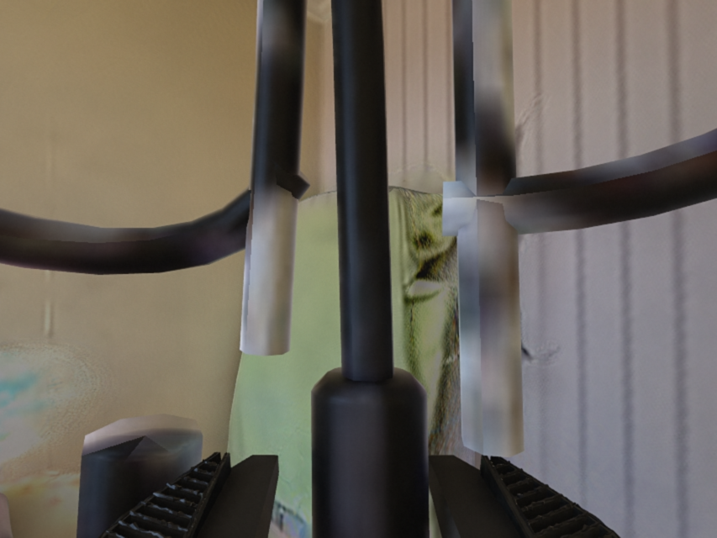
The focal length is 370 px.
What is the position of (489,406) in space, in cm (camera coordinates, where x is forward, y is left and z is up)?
(9.5, -3.3, -3.5)

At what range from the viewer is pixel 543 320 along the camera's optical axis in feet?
4.568

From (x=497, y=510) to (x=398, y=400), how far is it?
42 mm

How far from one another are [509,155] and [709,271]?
1368mm

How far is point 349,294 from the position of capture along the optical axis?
0.105 meters

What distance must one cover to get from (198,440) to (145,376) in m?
1.697

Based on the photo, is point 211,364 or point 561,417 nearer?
point 561,417

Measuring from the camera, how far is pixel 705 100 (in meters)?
1.101

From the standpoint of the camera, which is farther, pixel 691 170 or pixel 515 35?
pixel 515 35

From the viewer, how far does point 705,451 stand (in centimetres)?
109.3

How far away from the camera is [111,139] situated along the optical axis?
1.462 metres

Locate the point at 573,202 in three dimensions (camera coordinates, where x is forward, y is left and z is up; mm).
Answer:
(92, -51, 16)

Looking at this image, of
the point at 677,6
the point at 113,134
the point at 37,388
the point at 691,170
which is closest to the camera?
the point at 691,170

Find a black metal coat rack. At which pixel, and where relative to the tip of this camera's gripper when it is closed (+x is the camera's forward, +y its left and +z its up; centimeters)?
(484, 259), offset (-3.6, -3.4, 6.8)

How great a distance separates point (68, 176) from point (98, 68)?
460mm

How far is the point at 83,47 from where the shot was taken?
1398 mm

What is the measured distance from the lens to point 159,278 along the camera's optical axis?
158.6 cm

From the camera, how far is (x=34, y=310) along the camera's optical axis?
4.203 feet
